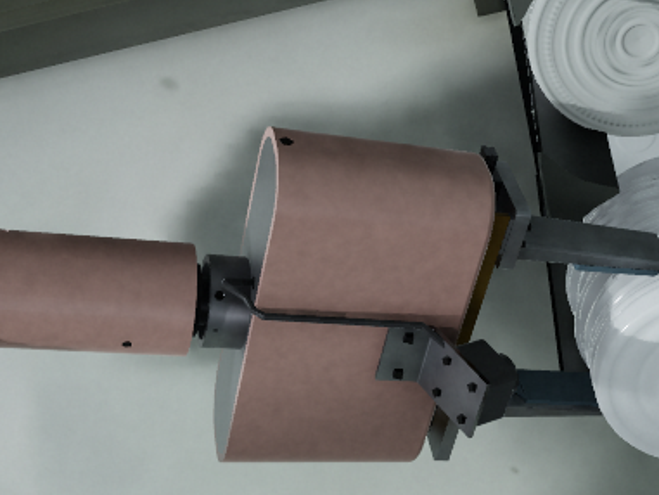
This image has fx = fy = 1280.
is the spot at pixel <556, 137> closer than 120 cm to the camera
(A) No
(B) Yes
=> B
Report the point-to-point distance between the spot at pixel <587, 302> and the spot at pixel <348, 400>.
(A) 11.4 cm
(B) 21.6 cm
(C) 6.1 cm
(D) 3.2 cm
=> A
So how far away from us is the spot at pixel <293, 398> in this picture?
(A) 195.1 cm
(B) 99.0 cm
(C) 50.2 cm
(D) 384.4 cm
=> C
Guess how far the spot at pixel <348, 400> is from the lens.
(A) 115.1 cm
(B) 50.8 cm
(C) 76.5 cm
=> B
What's the depth to the spot at pixel <587, 302>?
(A) 54.3 cm
(B) 101.4 cm
=> A
